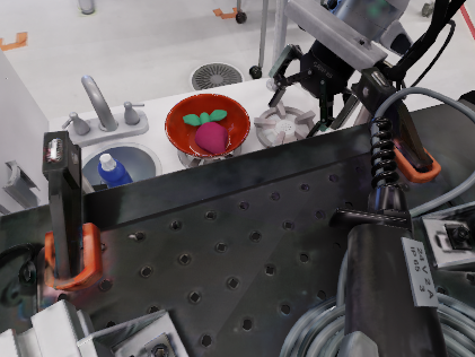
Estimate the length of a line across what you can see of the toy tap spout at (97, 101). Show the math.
Physical size ≈ 10.1 cm
Opposite edges: (84, 74), (112, 130)
Size in pixels = √((112 − 84)² + (130 − 74)²) = 63 px
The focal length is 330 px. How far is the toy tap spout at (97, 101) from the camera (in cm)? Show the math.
Distance from the camera = focal length × physical size ÷ size in pixels = 330 × 10.1 ÷ 63 = 52.9 cm
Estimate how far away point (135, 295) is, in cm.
20.2
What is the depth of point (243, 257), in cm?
21.9
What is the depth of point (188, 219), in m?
0.233
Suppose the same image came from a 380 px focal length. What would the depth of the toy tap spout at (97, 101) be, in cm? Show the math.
Distance from the camera = focal length × physical size ÷ size in pixels = 380 × 10.1 ÷ 63 = 60.9 cm
